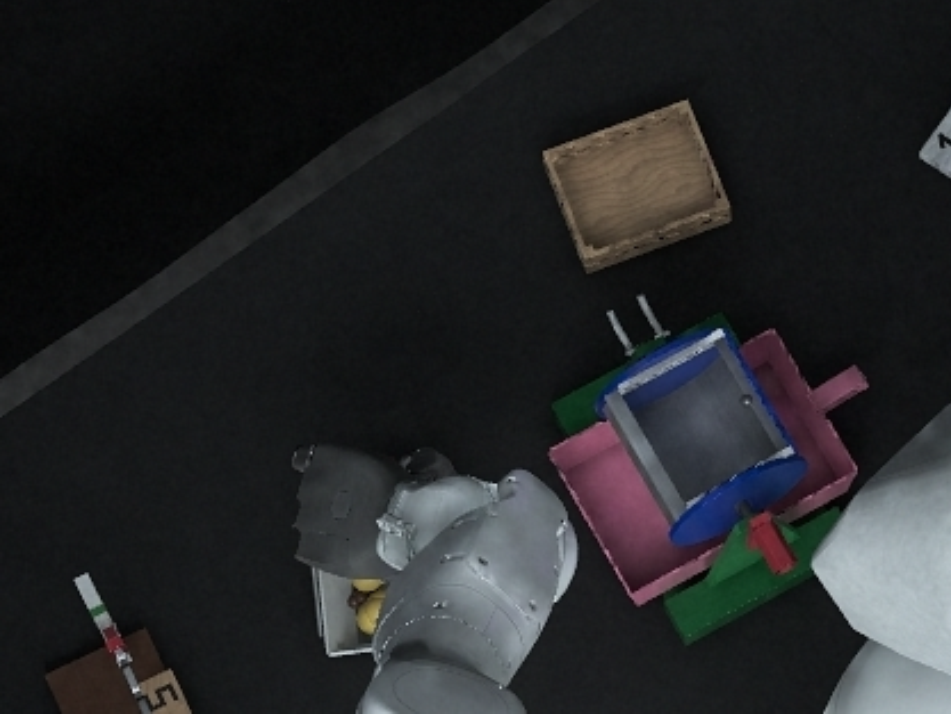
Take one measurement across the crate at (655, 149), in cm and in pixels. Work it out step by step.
True span ~ 9.3 cm
Edges: (615, 125), (659, 245)
Span in pixels = sqrt((659 - 615)**2 + (245 - 125)**2) = 128 px
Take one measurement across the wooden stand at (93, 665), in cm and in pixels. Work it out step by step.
True span ~ 7.8 cm
Edges: (50, 687), (150, 637)
Span in pixels = sqrt((150 - 50)**2 + (687 - 637)**2) = 112 px
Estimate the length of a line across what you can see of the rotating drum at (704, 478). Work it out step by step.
True span ~ 23.5 cm
Edges: (608, 312), (773, 597)
Span in pixels = sqrt((773 - 608)**2 + (597 - 312)**2) = 329 px
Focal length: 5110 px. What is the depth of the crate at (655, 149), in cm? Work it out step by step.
Depth = focal length * true span / span in pixels = 5110 * 9.3 / 128 = 371.3 cm
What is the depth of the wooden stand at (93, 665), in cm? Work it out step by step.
Depth = focal length * true span / span in pixels = 5110 * 7.8 / 112 = 355.9 cm
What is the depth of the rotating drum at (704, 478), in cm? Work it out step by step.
Depth = focal length * true span / span in pixels = 5110 * 23.5 / 329 = 365.0 cm
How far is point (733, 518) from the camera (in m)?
3.549
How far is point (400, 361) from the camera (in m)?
3.682
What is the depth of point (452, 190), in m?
3.722
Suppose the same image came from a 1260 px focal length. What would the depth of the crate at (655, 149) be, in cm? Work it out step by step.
Depth = focal length * true span / span in pixels = 1260 * 9.3 / 128 = 91.5 cm
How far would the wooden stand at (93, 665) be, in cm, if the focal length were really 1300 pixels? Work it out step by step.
Depth = focal length * true span / span in pixels = 1300 * 7.8 / 112 = 90.5 cm
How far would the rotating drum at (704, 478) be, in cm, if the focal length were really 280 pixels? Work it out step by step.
Depth = focal length * true span / span in pixels = 280 * 23.5 / 329 = 20.0 cm
